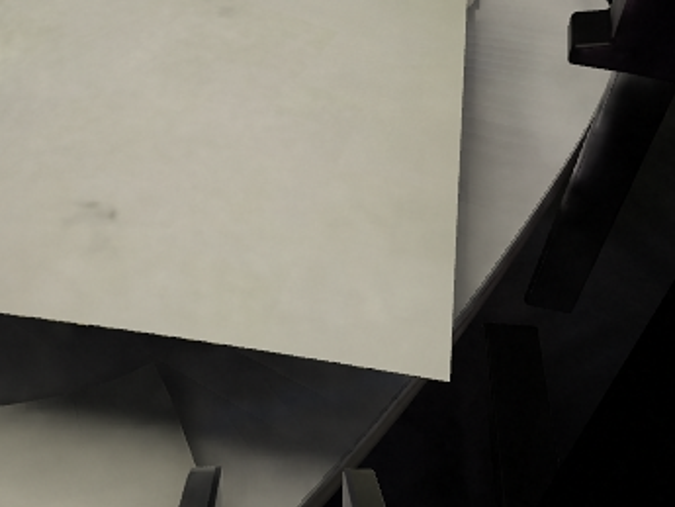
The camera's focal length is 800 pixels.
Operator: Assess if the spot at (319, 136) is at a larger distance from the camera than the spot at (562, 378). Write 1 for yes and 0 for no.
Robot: 0
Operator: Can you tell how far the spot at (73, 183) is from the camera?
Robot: Roughly 0.199 metres from the viewpoint.
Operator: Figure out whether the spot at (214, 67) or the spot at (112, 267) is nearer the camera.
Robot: That would be the spot at (112, 267).
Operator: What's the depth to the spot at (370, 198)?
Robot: I'd say 0.201 metres.
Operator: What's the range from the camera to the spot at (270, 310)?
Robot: Its depth is about 0.174 metres.
